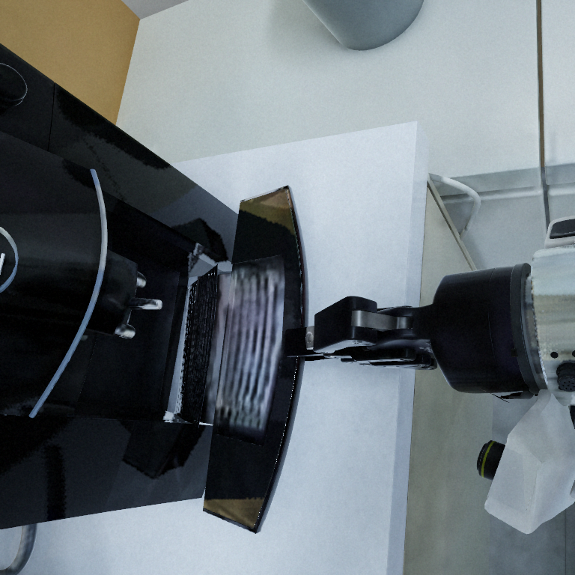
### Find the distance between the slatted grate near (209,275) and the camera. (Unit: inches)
about 17.7 inches

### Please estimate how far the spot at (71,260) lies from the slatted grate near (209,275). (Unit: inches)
about 7.1 inches

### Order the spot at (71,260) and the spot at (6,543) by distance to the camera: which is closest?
the spot at (71,260)

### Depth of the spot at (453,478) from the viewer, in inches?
about 24.7 inches

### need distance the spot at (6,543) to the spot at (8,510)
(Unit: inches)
about 14.2 inches

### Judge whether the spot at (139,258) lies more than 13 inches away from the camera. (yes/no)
yes

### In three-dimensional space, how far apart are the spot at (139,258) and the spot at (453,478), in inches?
about 19.1 inches

